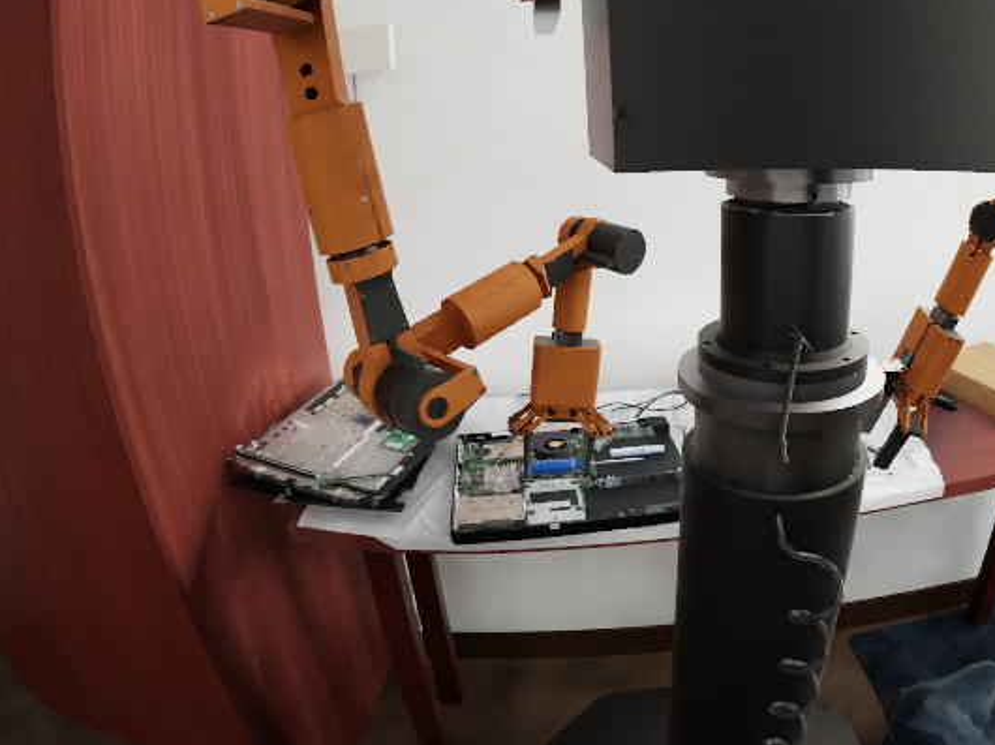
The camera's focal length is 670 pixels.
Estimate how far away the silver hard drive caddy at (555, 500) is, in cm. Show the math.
Physical size: about 7.4 cm
Edges: (525, 504), (581, 498)
Size in pixels = sqrt((581 - 525)^2 + (504 - 498)^2) = 56 px
Distance from the camera = focal length * physical size / size in pixels = 670 * 7.4 / 56 = 88.5 cm
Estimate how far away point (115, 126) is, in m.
0.665
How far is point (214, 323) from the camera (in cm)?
89.5
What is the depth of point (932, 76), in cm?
35.0
